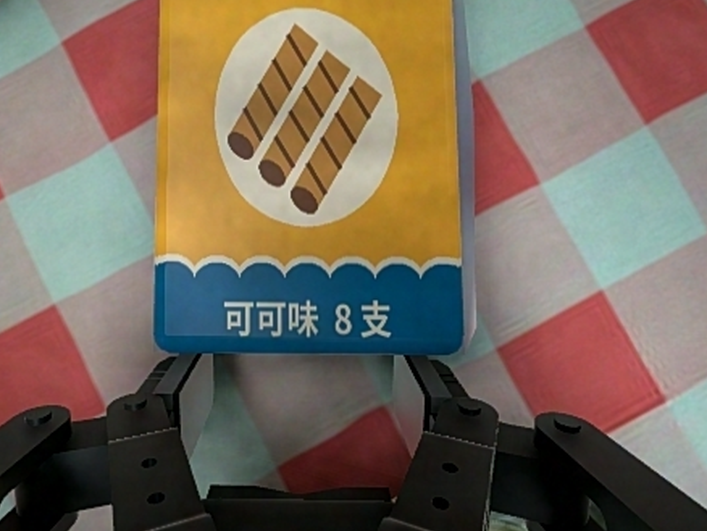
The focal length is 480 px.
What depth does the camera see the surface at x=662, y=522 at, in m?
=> 0.081 metres
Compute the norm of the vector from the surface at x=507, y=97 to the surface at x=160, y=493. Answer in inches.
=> 6.2 inches
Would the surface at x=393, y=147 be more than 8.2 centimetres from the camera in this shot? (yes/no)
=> Yes
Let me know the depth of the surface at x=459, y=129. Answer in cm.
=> 14.4 centimetres
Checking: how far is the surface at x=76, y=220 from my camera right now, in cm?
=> 15.4 centimetres
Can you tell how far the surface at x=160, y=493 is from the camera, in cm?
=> 7.0 centimetres
